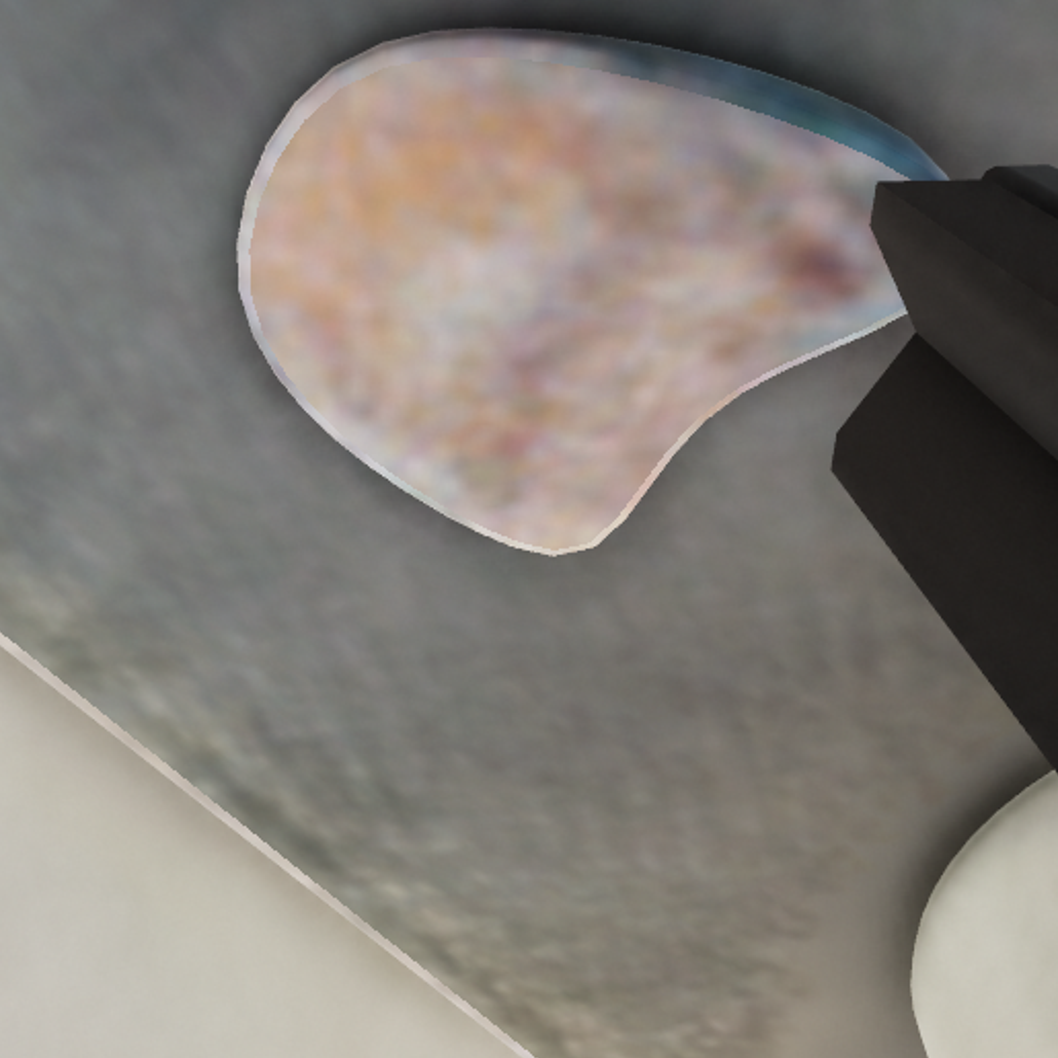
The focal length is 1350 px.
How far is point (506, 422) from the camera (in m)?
0.139
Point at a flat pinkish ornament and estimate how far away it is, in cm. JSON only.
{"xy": [524, 181], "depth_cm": 12.3}
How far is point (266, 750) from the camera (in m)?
0.183
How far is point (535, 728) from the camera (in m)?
0.174
